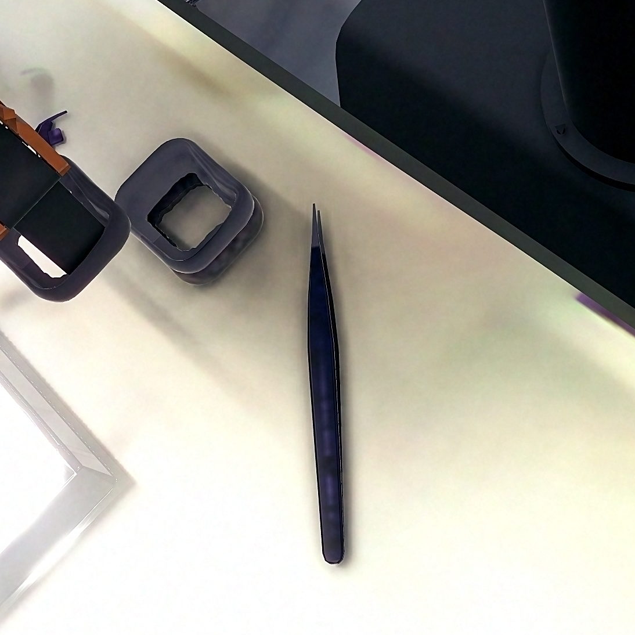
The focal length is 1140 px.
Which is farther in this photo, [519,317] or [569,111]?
[569,111]

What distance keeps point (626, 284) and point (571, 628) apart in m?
0.49

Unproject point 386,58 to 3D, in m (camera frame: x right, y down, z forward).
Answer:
(0.059, -0.220, 0.973)

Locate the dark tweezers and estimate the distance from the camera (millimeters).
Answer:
(330, 525), 414 millimeters

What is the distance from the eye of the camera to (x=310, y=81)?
148.9 centimetres

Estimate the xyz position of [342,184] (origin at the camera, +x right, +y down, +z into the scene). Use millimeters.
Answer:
(10, -55, 475)

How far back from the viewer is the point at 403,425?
426 mm

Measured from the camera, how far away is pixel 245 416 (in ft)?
1.47

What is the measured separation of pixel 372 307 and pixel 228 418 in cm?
7.1

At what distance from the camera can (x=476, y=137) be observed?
3.006ft

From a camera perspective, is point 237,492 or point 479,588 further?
point 237,492

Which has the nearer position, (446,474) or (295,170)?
(446,474)

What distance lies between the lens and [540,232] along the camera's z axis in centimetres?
86.7

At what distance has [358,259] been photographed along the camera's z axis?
459 millimetres

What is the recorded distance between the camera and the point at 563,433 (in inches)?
15.99

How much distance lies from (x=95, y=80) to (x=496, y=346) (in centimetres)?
23.8

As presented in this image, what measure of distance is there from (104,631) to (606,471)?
0.20 metres

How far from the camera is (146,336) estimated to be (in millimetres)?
475
